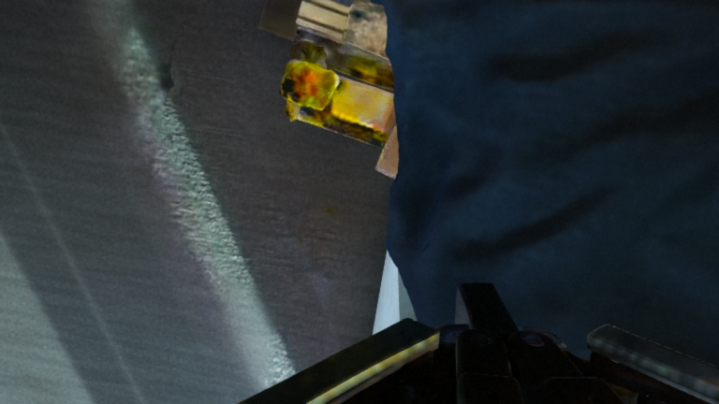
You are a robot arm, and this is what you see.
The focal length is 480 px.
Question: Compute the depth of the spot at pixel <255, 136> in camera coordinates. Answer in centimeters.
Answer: 92.1 cm

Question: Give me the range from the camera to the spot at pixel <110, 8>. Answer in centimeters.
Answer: 87.7 cm

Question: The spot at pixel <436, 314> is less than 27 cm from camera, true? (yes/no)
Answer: yes

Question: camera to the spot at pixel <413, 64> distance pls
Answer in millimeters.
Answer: 163 mm

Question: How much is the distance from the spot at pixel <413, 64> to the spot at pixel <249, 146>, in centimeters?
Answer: 80.1 cm

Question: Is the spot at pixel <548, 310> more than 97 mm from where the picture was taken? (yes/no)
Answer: yes

